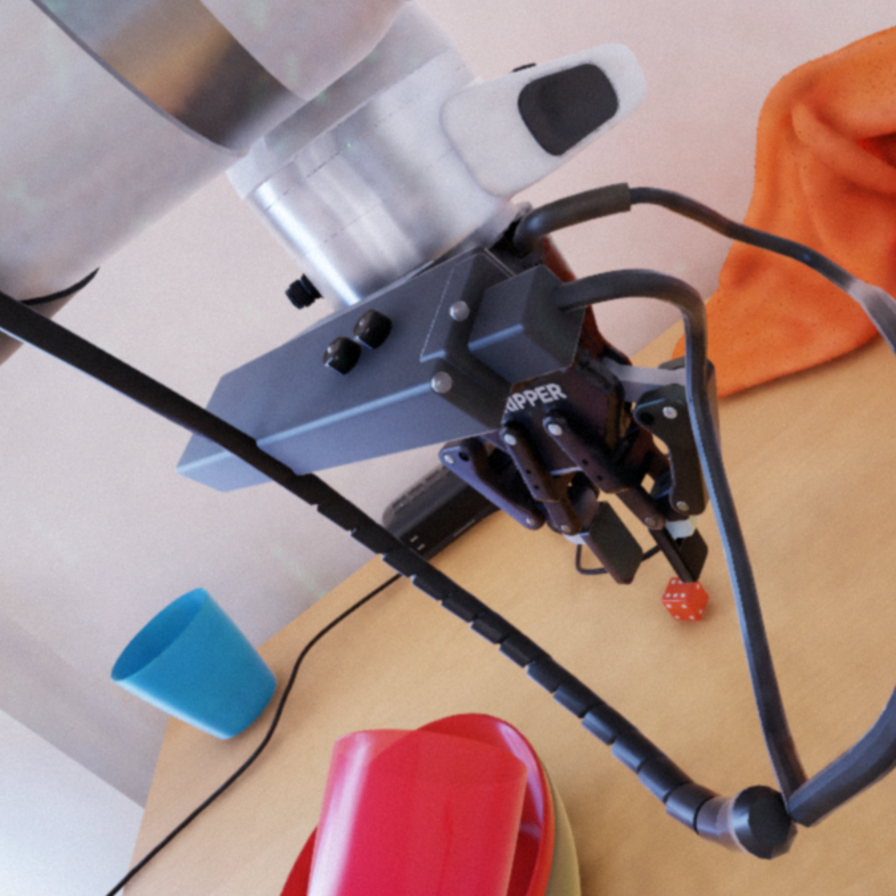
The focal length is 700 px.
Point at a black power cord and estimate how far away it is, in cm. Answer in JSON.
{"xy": [189, 818], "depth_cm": 43.4}
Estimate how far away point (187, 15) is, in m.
0.116
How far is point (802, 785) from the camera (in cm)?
12.4
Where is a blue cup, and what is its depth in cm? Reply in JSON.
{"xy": [173, 671], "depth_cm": 44.7}
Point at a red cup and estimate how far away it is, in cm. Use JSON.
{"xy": [374, 888], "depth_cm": 21.6}
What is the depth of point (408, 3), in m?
0.210
